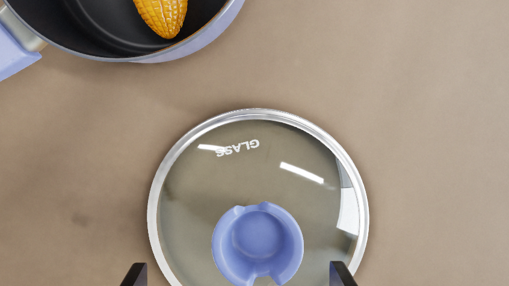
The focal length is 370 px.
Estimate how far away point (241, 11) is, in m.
0.295
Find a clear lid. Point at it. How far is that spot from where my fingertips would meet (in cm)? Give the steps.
Where the fingertips would meet: pixel (238, 269), depth ≈ 18.2 cm
Clear lid: pixel (214, 233), depth ≈ 23.9 cm
Ahead = object depth - fingertip depth = 23.9 - 18.2 = 5.7 cm
Right of the fingertips ≈ -1.6 cm
Down from the fingertips ≈ 0.3 cm
Distance = √(ahead² + right² + down²) = √(5.7² + (-1.6)² + 0.3²) = 5.9 cm
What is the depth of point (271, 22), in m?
0.294
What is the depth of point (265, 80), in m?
0.296
